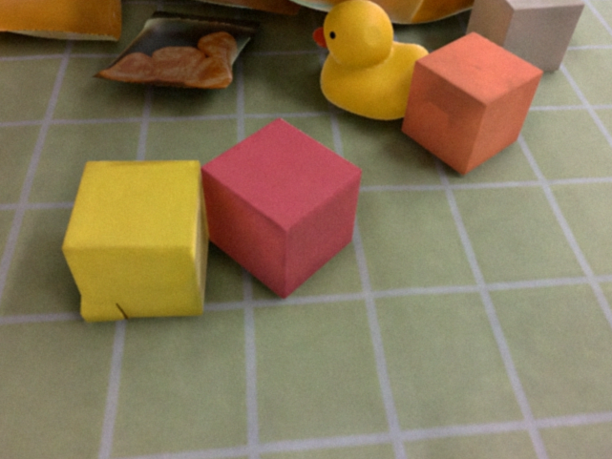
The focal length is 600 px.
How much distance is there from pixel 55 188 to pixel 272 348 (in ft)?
0.344

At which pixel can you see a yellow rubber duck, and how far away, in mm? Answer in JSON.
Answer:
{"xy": [368, 51], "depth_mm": 236}

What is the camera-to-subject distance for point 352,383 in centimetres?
17.8

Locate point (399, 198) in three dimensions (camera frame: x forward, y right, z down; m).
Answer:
(0.227, 0.035, -0.012)

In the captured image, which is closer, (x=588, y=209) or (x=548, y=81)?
(x=588, y=209)

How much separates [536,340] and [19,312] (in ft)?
0.531

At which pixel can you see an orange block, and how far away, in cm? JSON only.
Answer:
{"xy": [486, 111], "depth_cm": 21.2}

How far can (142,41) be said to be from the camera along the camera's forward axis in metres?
0.259

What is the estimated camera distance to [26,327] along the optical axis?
186 mm

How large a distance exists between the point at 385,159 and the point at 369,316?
74 mm

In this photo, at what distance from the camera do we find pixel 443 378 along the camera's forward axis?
0.179m

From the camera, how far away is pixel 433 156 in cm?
24.4

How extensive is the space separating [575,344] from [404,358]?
5.5 cm

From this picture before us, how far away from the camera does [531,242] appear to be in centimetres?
21.6

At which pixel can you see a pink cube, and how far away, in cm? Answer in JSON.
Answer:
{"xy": [265, 209], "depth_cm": 17.4}

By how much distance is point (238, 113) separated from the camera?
10.09 inches

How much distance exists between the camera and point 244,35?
284 millimetres

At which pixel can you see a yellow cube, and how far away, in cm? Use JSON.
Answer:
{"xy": [126, 220], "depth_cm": 16.9}

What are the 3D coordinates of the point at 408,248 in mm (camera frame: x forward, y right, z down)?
(211, 36, 7)

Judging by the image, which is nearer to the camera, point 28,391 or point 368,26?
point 28,391

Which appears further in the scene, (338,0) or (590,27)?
(590,27)
